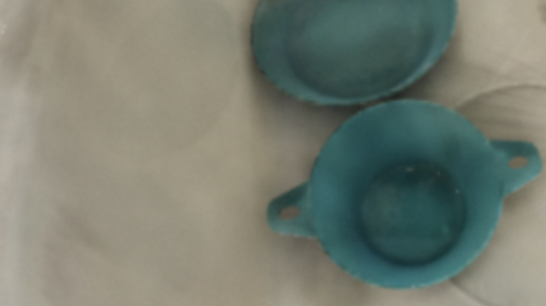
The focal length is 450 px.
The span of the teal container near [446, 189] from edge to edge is 99mm.
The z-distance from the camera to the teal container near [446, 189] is 265mm.
